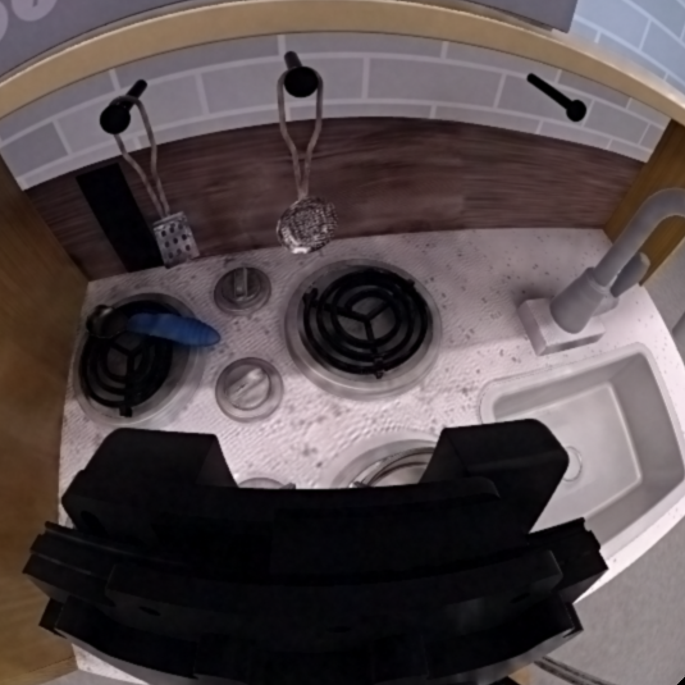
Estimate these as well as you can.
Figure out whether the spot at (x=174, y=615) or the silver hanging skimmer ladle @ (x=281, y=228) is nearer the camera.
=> spot at (x=174, y=615)
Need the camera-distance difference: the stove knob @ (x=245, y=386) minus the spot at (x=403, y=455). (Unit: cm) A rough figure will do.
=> 4
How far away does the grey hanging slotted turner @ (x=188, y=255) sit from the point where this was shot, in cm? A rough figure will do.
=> 25
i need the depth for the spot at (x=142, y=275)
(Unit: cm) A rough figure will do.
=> 31
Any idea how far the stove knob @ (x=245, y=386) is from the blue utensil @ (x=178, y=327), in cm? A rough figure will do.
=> 7
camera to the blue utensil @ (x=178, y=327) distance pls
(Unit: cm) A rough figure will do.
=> 25
